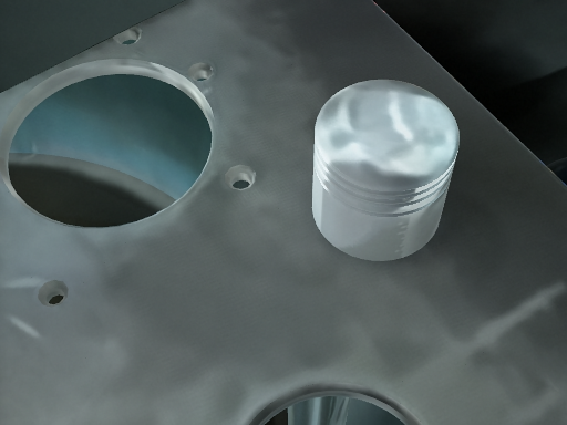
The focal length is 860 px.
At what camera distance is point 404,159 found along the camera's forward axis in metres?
0.260

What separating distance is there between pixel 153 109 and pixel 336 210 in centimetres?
28.9

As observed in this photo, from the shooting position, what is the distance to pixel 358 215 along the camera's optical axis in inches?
10.60

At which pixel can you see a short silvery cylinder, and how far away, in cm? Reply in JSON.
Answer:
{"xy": [382, 152], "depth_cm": 26.2}

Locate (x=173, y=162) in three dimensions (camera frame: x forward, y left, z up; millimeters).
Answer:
(557, 71, 32)

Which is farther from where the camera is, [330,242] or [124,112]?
[124,112]

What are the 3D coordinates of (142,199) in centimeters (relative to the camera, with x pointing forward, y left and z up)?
(57.7, 9.4, 0.9)

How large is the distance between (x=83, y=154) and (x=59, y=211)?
0.150 feet

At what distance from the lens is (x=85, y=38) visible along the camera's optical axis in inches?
13.70

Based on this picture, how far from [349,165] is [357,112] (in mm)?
21

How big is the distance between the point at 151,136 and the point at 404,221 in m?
0.315

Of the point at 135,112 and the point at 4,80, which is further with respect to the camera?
the point at 135,112

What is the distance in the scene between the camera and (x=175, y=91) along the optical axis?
1.701ft

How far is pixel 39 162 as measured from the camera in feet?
1.952

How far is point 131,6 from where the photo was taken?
14.09 inches

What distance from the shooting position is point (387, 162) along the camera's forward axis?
0.852ft

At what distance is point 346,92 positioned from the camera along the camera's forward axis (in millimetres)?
277

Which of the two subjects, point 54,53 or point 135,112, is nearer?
point 54,53
